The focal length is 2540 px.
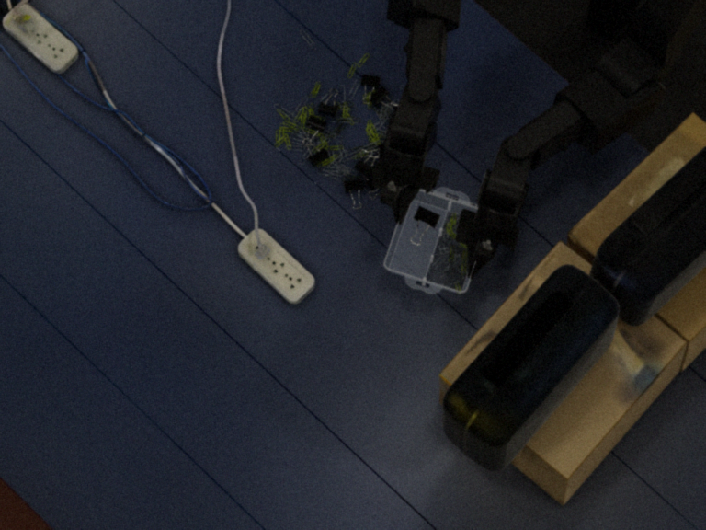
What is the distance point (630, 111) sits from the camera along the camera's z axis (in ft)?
13.979

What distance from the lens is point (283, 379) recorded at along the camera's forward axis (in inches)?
169.44

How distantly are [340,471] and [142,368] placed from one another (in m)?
0.381

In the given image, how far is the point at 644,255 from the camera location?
398.6 centimetres

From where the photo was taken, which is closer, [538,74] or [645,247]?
[645,247]

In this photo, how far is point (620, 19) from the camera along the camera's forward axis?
5043 mm

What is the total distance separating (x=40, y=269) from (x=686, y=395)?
1.122 meters

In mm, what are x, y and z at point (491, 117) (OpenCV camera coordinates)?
(242, -258, 4457)

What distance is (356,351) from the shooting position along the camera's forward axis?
4.319m

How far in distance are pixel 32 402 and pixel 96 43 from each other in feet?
2.185

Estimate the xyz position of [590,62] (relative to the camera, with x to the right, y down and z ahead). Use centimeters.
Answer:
(47.1, -40.1, 503.9)

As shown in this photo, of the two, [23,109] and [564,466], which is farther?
[23,109]

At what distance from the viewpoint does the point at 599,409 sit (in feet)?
13.483

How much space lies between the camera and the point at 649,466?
13.931ft

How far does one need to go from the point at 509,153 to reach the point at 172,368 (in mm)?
681

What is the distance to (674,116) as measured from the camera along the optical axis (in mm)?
5000
